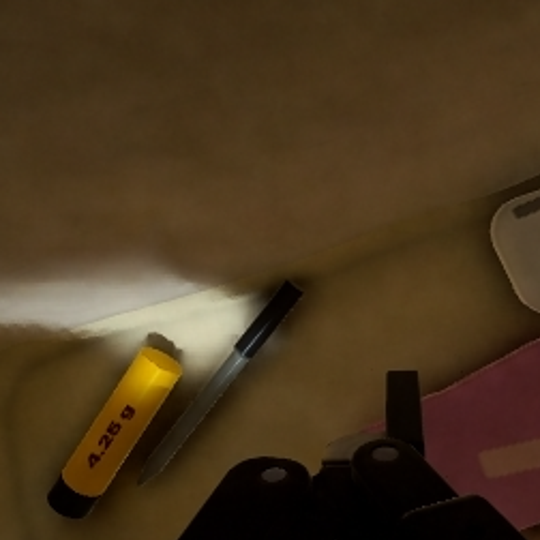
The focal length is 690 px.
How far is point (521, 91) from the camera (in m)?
0.172
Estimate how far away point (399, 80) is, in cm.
15.0
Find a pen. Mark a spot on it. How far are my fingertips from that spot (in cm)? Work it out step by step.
Where the fingertips would meet: pixel (538, 399), depth ~ 16.7 cm
Pen: pixel (159, 461), depth ~ 24.5 cm
Ahead = object depth - fingertip depth = 24.5 - 16.7 = 7.8 cm
Right of the fingertips ~ -11.5 cm
Down from the fingertips ~ 3.4 cm
Total distance = sqrt(ahead**2 + right**2 + down**2) = sqrt(7.8**2 + (-11.5)**2 + 3.4**2) = 14.3 cm
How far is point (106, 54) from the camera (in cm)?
11.2
